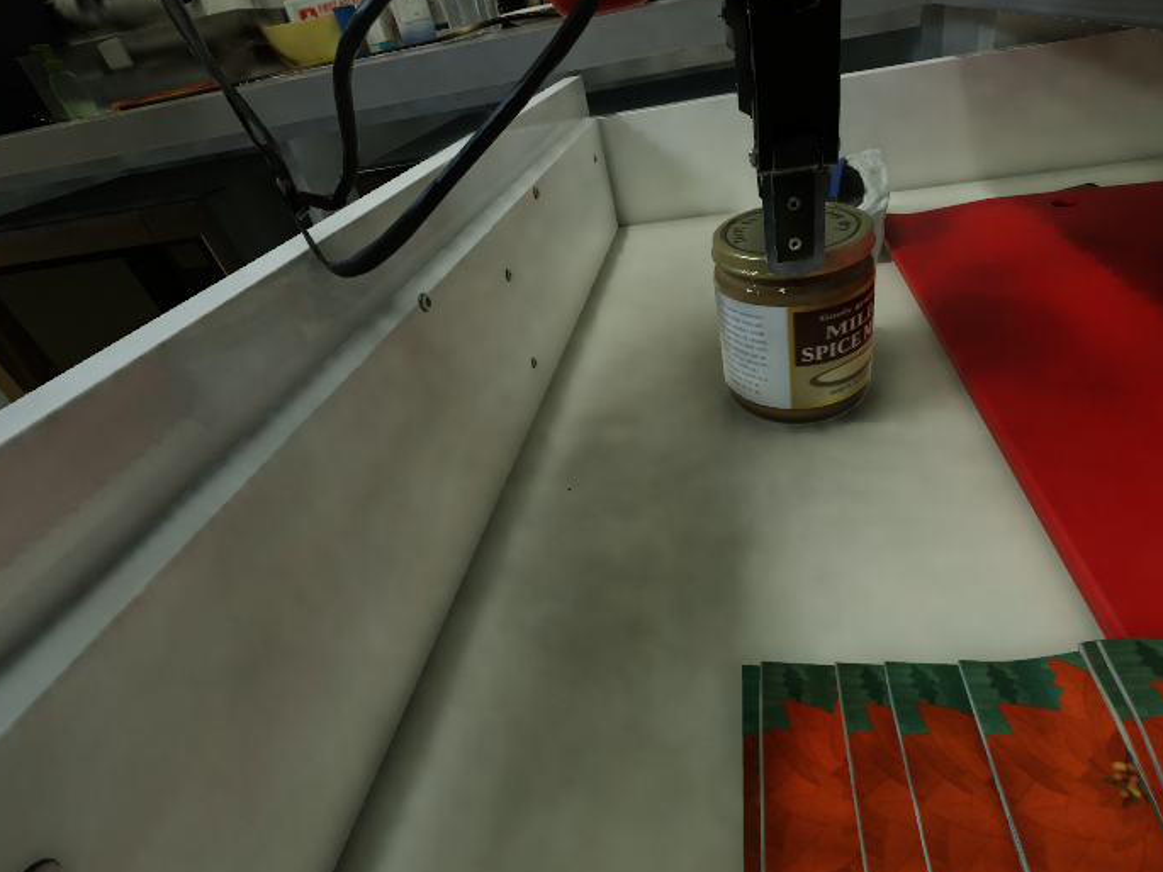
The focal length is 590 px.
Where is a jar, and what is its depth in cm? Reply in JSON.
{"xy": [805, 380], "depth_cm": 27.0}
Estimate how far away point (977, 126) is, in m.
0.502
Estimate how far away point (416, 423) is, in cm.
22.2
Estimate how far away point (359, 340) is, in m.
0.209
